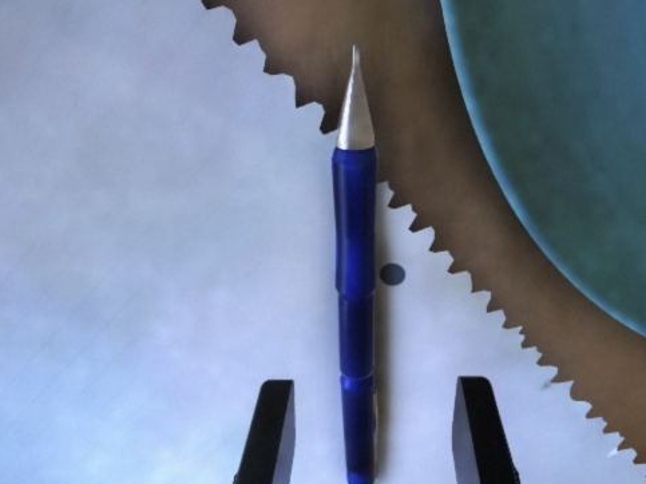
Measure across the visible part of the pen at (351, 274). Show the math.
Real span ≈ 1.0 cm
Edges: (334, 274), (375, 274)
Apparent span = 375 − 334 = 41 px
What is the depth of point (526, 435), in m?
0.14
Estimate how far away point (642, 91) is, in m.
0.11
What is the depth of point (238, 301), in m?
0.13
